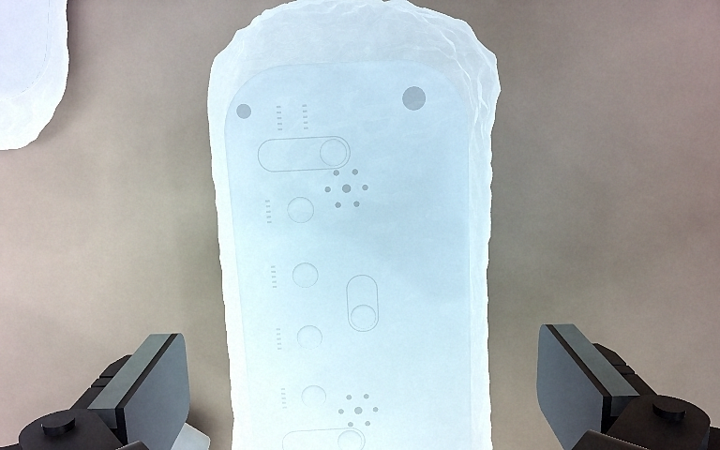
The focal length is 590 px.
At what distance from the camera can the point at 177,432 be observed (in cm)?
13.5

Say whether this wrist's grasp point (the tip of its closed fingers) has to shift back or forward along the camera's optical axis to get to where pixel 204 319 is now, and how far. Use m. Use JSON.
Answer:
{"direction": "forward", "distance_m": 0.075}

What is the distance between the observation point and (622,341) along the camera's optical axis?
0.747ft

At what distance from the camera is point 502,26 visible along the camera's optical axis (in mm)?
203

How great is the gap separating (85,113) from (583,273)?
0.189 m

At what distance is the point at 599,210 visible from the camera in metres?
0.217

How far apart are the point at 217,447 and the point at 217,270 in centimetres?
7.4

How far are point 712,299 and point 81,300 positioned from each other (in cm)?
23.9

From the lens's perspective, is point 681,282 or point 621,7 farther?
point 681,282

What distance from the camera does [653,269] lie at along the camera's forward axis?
222mm

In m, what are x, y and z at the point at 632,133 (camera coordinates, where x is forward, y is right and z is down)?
(0.211, 0.097, -0.033)

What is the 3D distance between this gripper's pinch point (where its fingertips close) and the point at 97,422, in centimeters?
6.7

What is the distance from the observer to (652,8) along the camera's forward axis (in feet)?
0.663

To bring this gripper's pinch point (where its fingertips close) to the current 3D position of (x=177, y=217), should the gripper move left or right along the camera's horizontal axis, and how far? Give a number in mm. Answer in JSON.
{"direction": "left", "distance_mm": 67}

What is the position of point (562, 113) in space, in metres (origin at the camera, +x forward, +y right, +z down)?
(0.209, 0.071, -0.039)

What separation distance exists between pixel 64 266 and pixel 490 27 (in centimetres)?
17.6

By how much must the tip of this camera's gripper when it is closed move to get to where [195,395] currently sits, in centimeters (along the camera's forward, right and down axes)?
(8.1, -6.5, 3.4)

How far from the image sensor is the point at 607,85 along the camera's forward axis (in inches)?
8.16

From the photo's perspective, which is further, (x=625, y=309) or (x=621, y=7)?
(x=625, y=309)

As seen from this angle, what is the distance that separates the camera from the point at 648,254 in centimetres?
22.0

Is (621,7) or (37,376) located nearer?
(621,7)

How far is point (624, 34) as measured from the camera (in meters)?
0.204

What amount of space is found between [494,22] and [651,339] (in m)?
0.133

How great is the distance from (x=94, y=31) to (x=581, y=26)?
0.167 metres

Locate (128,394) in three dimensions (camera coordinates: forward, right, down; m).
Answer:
(0.110, -0.043, 0.032)
